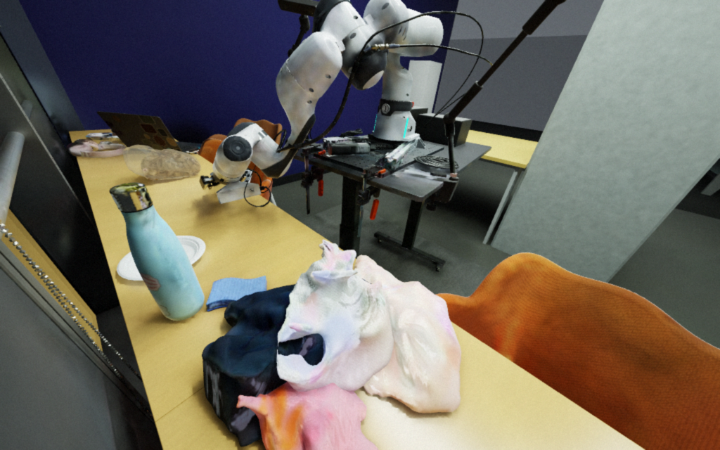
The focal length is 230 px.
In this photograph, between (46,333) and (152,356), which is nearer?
(46,333)

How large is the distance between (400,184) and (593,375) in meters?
0.652

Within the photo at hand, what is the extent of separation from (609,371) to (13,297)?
3.397 ft

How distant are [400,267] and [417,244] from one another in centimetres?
36.8

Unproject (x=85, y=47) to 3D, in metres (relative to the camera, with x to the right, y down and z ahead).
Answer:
(-1.712, -1.107, 1.439)

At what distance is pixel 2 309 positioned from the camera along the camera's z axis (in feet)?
0.819

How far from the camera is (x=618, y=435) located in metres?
0.345

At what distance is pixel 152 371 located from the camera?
0.370 m

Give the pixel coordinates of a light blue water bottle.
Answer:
[153, 240]

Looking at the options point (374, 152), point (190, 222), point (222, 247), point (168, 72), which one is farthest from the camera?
point (168, 72)

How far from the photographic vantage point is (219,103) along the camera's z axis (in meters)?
2.063

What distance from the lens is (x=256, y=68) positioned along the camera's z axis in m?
2.169

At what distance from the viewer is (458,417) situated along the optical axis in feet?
1.145

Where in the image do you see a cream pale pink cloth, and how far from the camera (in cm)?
(417, 337), 39.9 cm

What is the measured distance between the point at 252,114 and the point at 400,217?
181.3 cm

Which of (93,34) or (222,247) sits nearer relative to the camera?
(222,247)

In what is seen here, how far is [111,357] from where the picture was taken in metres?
1.032

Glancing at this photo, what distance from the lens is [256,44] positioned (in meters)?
2.093

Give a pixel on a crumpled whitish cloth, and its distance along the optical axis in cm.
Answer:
(331,292), 40.1 cm

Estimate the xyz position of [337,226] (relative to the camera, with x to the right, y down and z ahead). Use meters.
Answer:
(-0.207, 0.016, 2.157)
